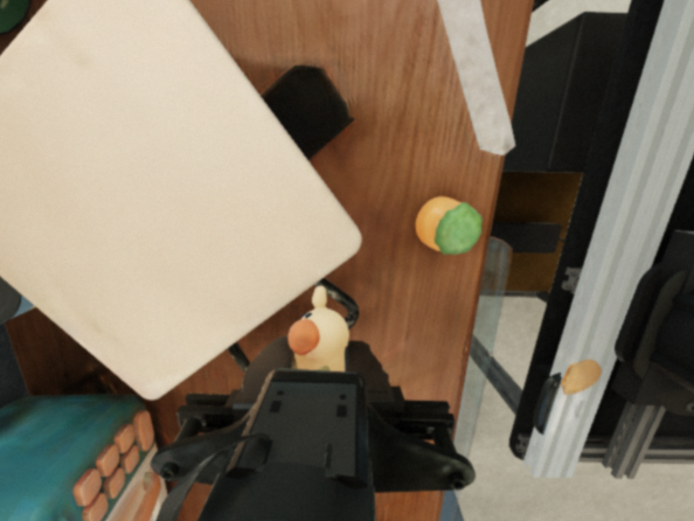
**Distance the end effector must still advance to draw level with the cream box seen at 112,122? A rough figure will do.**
1 cm

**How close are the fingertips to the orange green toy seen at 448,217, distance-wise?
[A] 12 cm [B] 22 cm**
A

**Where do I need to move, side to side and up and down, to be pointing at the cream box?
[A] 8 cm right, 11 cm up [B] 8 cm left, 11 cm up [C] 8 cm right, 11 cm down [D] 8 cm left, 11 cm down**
B

